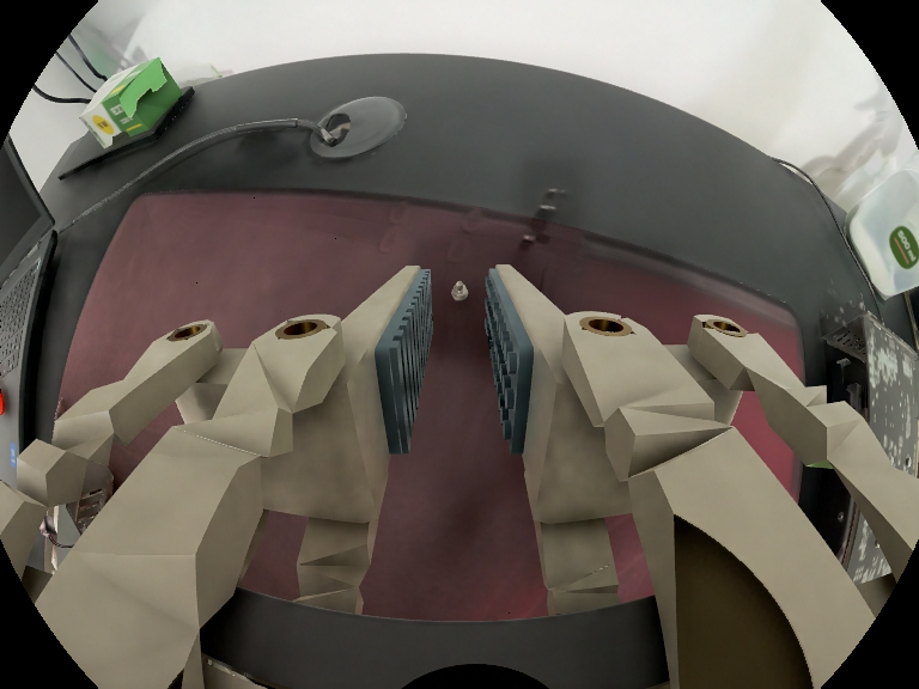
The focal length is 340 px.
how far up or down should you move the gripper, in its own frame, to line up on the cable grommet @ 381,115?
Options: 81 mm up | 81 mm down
81 mm up
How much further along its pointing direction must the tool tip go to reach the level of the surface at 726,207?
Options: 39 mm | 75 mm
75 mm
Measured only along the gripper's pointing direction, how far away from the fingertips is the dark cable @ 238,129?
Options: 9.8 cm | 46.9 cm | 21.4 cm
9.8 cm
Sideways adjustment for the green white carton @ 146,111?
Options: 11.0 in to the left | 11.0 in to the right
11.0 in to the left
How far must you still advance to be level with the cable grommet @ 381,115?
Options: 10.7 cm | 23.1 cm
10.7 cm
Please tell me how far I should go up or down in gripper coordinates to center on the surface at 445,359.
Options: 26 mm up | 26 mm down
26 mm down
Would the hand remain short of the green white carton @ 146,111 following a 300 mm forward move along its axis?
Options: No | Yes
No
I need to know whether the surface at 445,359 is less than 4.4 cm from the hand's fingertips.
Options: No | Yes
Yes
